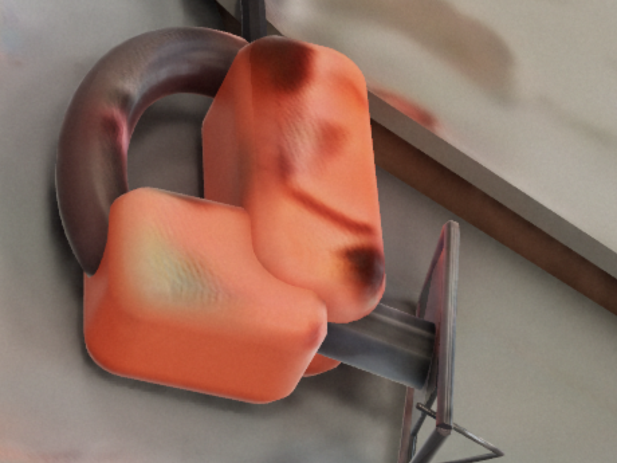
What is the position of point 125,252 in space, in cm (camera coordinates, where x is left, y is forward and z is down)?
(8.2, 112.5, 1.0)

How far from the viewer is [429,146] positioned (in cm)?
130.7

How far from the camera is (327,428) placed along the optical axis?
119.4cm

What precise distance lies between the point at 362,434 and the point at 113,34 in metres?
0.261

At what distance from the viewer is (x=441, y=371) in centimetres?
113.7

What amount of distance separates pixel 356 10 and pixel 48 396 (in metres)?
0.317

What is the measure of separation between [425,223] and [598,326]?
0.347 ft

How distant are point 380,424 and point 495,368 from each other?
0.293ft

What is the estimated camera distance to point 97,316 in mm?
1134

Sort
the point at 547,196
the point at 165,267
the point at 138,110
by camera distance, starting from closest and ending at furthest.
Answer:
the point at 165,267 < the point at 138,110 < the point at 547,196

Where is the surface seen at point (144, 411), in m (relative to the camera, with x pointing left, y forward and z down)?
(0.075, 1.150, 0.082)

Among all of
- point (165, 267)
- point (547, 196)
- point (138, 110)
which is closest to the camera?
point (165, 267)

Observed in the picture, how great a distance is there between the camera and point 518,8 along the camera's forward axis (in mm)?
1406

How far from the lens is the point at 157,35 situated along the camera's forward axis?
124.6 centimetres

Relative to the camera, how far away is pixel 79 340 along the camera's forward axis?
1.161 metres

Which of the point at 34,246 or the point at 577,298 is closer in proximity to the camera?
the point at 34,246

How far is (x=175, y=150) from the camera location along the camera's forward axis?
127.4 cm

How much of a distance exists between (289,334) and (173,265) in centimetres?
6.1

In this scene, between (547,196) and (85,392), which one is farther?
(547,196)

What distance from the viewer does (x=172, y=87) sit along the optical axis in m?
1.248

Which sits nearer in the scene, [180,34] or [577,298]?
[180,34]

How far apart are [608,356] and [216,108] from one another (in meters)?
0.245

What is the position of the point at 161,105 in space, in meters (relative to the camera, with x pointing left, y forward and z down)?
(0.075, 1.292, -0.065)
